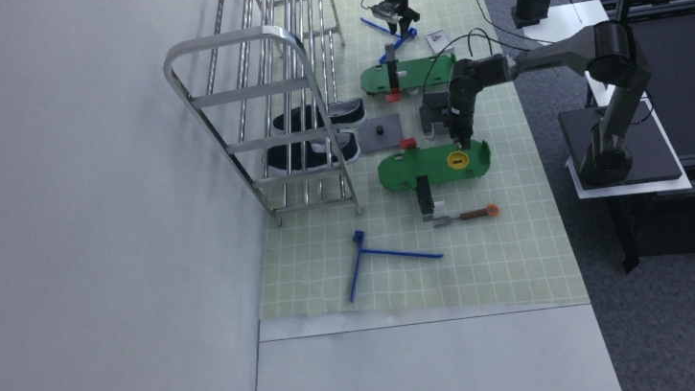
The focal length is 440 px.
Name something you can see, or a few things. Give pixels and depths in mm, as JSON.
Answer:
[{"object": "navy canvas shoe", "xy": [342, 119], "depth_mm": 1153}, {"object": "green platform", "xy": [371, 78], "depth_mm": 1301}, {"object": "box lid", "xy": [382, 134], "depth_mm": 1240}, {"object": "silver metal shoe rack", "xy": [244, 34], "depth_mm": 628}]

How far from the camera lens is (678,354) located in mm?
1522

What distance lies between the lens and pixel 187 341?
756 mm

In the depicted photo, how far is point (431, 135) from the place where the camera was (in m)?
0.96

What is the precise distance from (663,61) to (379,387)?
1192mm

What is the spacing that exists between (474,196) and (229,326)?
65.0 cm

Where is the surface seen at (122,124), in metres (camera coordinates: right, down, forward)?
(-0.330, -0.106, 0.641)

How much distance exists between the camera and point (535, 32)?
1.34 m

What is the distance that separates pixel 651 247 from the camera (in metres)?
1.50

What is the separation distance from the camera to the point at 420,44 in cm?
139.0

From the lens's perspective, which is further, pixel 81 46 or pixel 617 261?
pixel 617 261

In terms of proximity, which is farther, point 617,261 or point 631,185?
point 617,261

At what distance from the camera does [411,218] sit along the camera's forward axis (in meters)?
1.12

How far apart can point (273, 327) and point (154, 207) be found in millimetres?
478

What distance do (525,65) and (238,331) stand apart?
786mm

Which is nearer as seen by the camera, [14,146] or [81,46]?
[14,146]

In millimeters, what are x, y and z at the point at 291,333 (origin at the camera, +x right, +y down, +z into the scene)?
(-127, 317, 1043)

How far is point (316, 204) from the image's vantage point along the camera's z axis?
1097 millimetres
